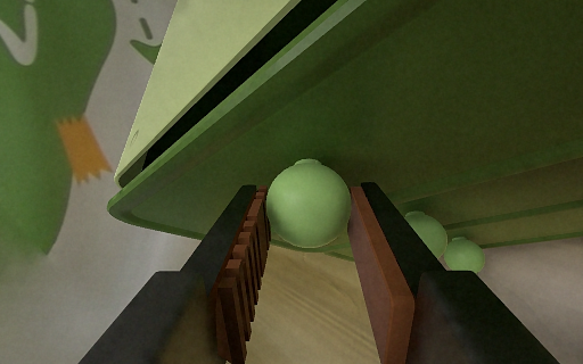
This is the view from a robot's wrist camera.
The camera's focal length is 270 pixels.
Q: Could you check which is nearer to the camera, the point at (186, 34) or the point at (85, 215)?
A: That would be the point at (186, 34).
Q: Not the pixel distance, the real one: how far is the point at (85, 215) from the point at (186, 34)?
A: Roughly 0.315 metres in a straight line.
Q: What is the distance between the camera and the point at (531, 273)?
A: It's 0.175 metres away.
